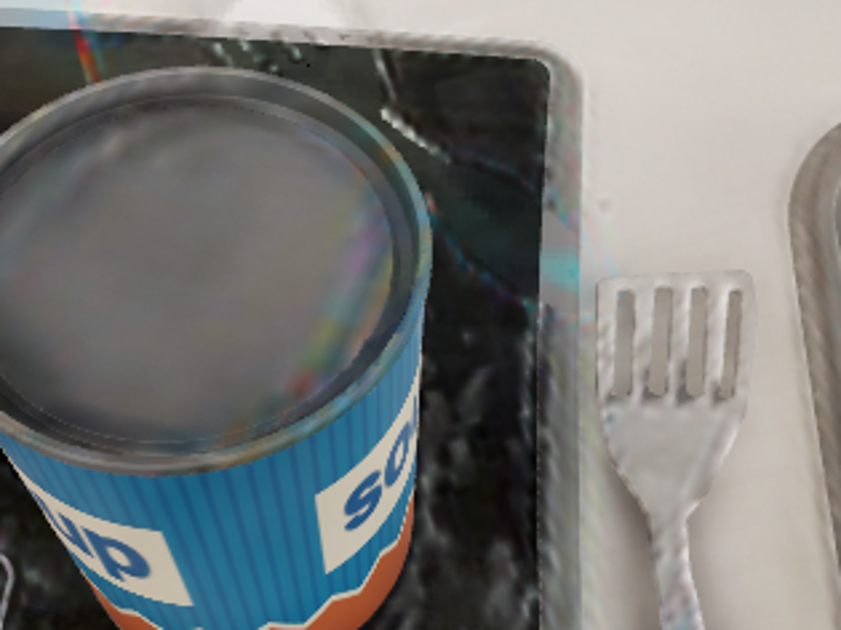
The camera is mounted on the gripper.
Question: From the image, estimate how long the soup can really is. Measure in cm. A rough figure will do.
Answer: Approximately 10 centimeters.

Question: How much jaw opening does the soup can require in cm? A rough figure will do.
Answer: Approximately 6 centimeters.

